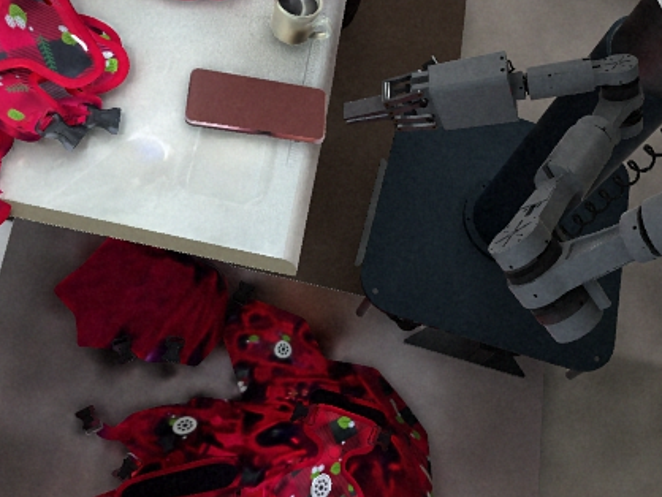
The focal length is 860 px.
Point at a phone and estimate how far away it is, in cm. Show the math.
Location: (281, 102)
Endpoints: (186, 95), (326, 117)
Size in the image = √((326 - 186)² + (117 - 95)²) = 142 px
Actual size ≈ 17.3 cm
Distance = focal length · actual size / size in the image = 860 · 17.3 / 142 = 104.8 cm
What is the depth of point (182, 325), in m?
1.650
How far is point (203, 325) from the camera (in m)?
1.671
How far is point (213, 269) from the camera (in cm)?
168.6
